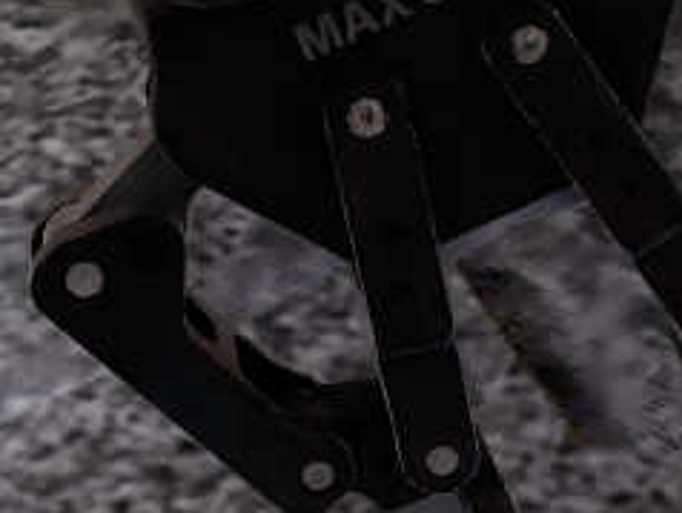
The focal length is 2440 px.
From where the picture was taken, point column 379, row 118 is about 0.348m away.
From where the picture was taken, point column 138, row 75 is about 0.524m away.
From where the picture was taken, point column 61, row 70 is about 0.527m away.
